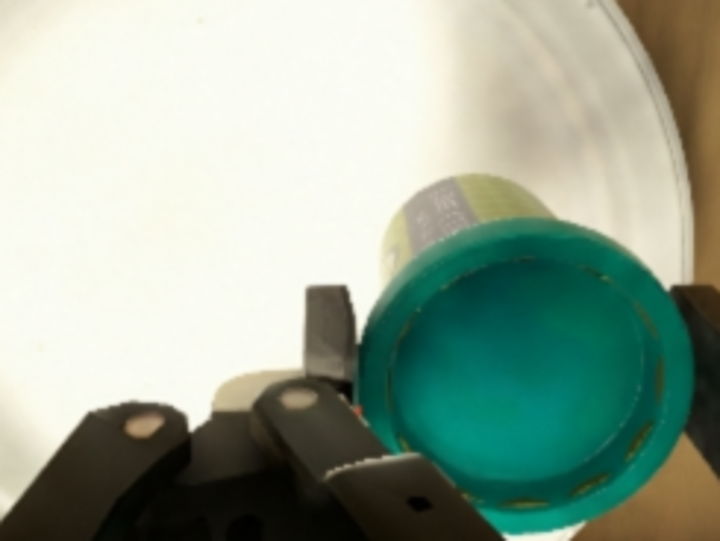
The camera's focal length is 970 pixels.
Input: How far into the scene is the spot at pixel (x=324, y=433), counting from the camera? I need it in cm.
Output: 11.2 centimetres
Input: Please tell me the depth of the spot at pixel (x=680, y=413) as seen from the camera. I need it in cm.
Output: 15.3 centimetres
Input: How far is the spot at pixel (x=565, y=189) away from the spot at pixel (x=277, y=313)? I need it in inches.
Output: 3.1 inches
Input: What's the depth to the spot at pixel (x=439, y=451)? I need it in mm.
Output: 160 millimetres
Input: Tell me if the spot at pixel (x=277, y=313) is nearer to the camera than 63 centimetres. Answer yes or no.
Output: Yes
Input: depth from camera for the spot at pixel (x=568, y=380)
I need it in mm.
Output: 156 millimetres
